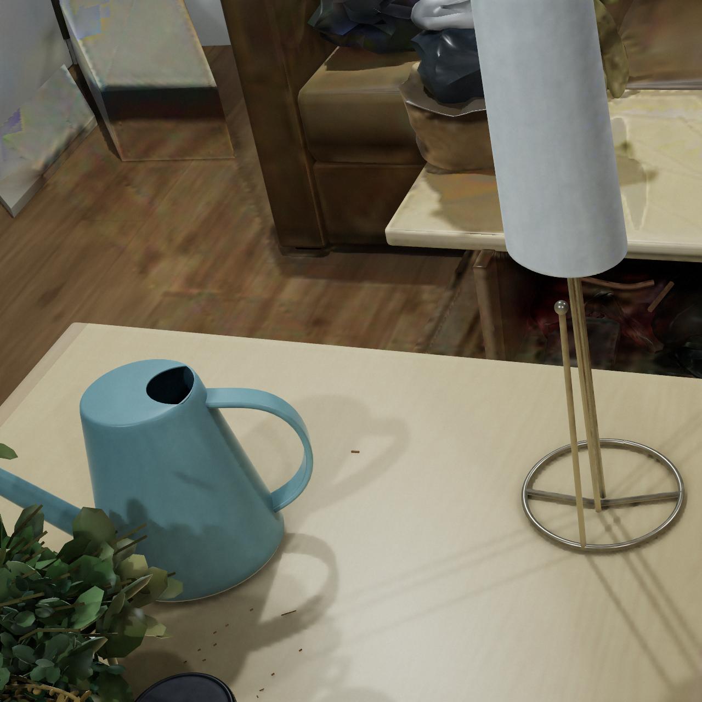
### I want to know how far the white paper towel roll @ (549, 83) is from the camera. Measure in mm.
838

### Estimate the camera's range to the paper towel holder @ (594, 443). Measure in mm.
1077

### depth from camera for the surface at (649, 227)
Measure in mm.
2042

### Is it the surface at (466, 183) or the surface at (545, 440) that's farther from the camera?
surface at (466, 183)

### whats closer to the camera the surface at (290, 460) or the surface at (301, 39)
surface at (290, 460)

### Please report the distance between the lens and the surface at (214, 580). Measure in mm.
1093

